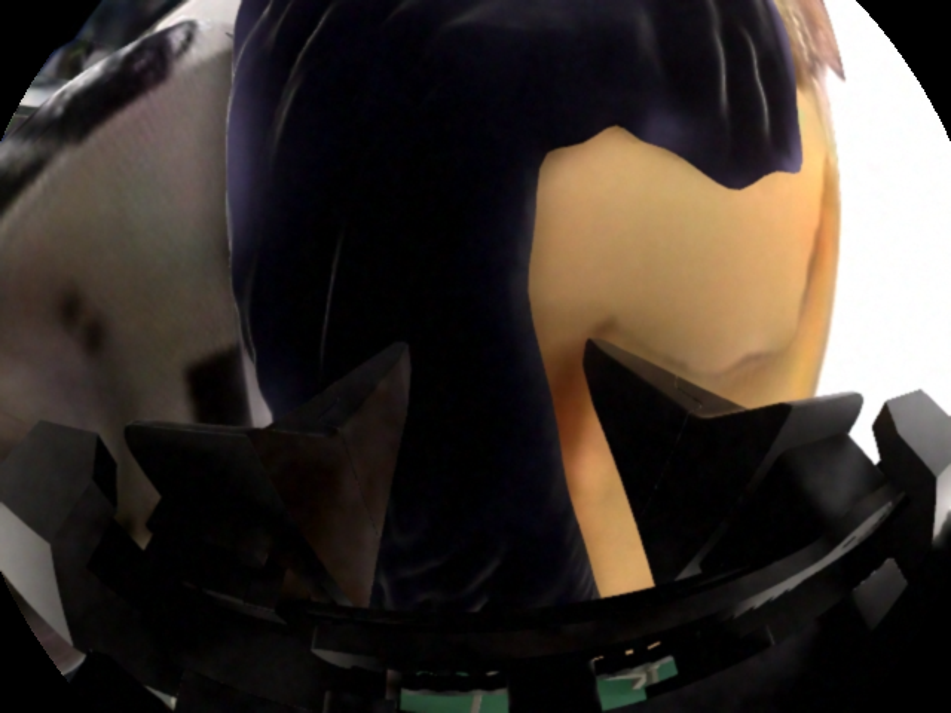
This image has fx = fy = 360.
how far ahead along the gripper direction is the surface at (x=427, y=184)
0.026 m
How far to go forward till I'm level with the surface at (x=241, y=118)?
0.048 m
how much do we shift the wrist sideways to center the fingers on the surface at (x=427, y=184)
0.022 m left
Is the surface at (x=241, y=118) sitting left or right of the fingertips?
left
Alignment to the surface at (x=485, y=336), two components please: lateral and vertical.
0.004 m left; 0.002 m up
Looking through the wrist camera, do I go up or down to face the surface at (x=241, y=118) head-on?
up
